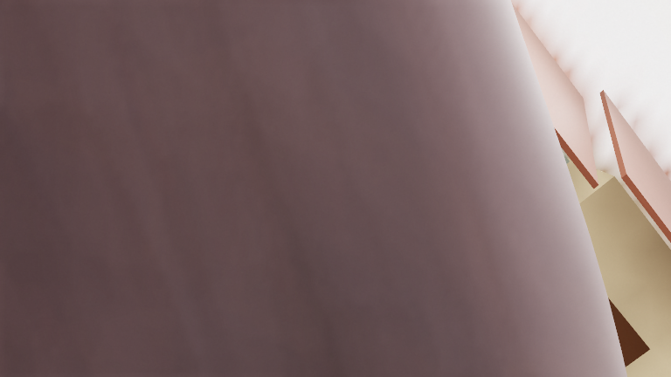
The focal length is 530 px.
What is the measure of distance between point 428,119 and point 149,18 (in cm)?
1.8

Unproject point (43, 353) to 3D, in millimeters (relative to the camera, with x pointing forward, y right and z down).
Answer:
(28, -16, 9)

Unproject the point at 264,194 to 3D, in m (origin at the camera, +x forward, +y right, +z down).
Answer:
(0.030, -0.004, 0.000)

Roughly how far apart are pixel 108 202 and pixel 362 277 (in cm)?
1.5

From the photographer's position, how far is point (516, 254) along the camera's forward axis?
0.129ft

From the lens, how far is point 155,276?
1.11 inches

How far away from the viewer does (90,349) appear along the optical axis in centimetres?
2.8

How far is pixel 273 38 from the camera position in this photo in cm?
3.0

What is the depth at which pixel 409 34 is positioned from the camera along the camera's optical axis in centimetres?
3.3

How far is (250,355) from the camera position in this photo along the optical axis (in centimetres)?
3.0

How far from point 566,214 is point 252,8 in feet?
0.109

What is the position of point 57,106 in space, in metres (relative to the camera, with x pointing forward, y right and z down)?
(0.027, -0.014, -0.004)

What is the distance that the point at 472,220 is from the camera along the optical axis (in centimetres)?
3.6

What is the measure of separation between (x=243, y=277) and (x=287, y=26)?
0.57 inches

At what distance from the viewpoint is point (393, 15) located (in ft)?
0.108

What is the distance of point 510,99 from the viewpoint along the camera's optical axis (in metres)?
0.043

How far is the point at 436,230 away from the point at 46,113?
2.3 cm
